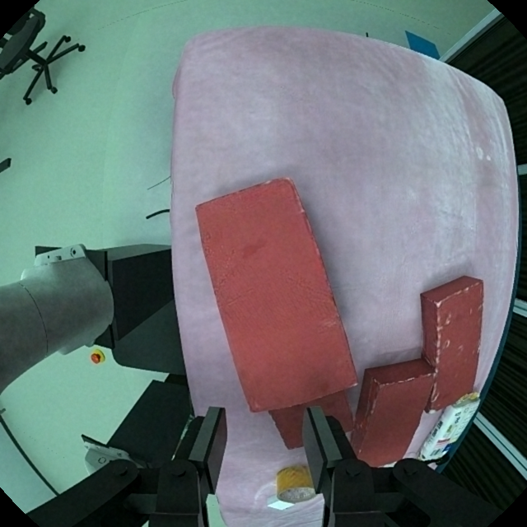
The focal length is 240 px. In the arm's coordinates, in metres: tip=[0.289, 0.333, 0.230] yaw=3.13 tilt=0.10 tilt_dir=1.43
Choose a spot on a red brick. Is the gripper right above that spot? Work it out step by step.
Red brick: at (300, 327)
Spot straight below the gripper: (266, 320)
Offset right in the image ≈ 0.033 m
Offset up in the image ≈ -0.006 m
Image right, in the arm's axes = (cos(yaw), sin(yaw)) = (cos(3.13), sin(3.13)) = (-1.000, 0.012)
Image up, in the arm's axes = (-sin(yaw), cos(yaw)) = (-0.012, -1.000)
Move = offset right × image right + offset up × image up = 0.033 × (-1.000, 0.012) + (-0.006) × (-0.012, -1.000) = (-0.033, 0.006) m
Goal = tip + move = (0.289, 0.333) + (-0.033, 0.006) = (0.256, 0.339) m
Length of the move = √((-0.033)² + 0.006²) = 0.034 m
Lined up (within 0.02 m)? 0.034 ≥ 0.02, so no
